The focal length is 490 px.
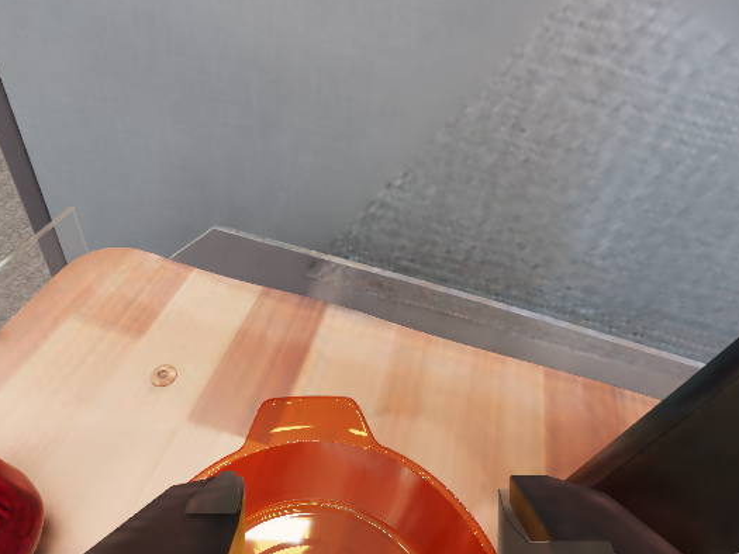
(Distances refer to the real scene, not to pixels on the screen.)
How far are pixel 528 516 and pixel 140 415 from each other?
13.6 cm

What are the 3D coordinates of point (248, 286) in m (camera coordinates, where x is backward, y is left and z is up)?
(-0.203, 0.051, -0.004)

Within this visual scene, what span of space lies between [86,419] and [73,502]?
0.026 metres

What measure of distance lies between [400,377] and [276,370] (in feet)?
0.150

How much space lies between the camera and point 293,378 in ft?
0.577

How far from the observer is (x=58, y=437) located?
149 mm

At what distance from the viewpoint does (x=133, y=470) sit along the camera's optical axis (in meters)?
0.146

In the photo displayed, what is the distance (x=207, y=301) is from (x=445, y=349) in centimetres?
9.7

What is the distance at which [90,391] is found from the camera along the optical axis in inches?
6.33

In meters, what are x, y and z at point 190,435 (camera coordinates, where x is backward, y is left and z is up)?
(-0.156, 0.057, -0.051)

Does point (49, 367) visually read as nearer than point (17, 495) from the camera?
No

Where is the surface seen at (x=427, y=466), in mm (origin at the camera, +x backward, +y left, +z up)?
(-161, -18, -61)

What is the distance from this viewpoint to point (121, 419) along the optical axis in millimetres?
156

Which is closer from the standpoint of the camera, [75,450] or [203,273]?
[75,450]

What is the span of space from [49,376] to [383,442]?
4.50 inches

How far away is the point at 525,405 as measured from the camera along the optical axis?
183 millimetres

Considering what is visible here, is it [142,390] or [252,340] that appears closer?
[142,390]

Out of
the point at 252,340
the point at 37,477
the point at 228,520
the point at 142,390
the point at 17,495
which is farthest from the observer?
the point at 252,340

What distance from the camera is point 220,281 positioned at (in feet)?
0.665

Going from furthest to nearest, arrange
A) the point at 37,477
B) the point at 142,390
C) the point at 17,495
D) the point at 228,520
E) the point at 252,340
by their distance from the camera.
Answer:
the point at 252,340 → the point at 142,390 → the point at 37,477 → the point at 17,495 → the point at 228,520

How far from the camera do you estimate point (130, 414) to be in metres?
0.157

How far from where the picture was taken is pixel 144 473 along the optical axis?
5.74 inches
